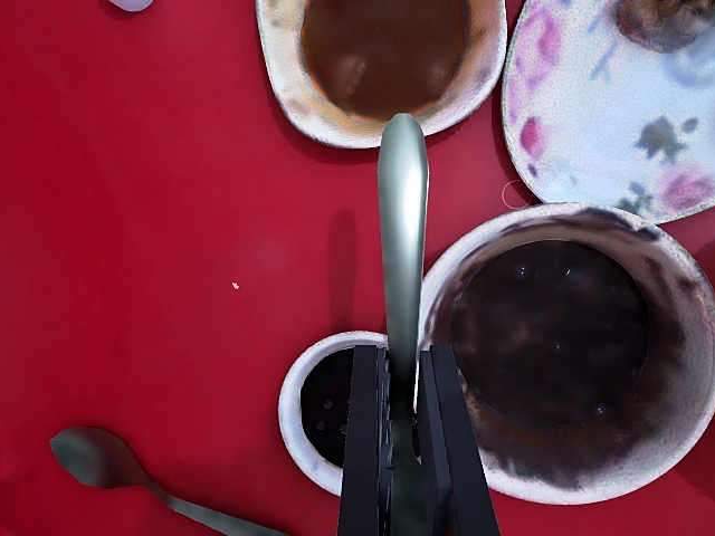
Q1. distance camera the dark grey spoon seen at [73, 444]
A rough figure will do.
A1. 0.28 meters

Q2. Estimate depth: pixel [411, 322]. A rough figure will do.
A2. 0.14 meters

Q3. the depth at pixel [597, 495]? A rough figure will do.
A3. 0.19 meters

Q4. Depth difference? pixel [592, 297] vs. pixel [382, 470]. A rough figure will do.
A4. 0.11 meters

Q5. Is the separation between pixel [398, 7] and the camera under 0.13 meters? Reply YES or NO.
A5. NO

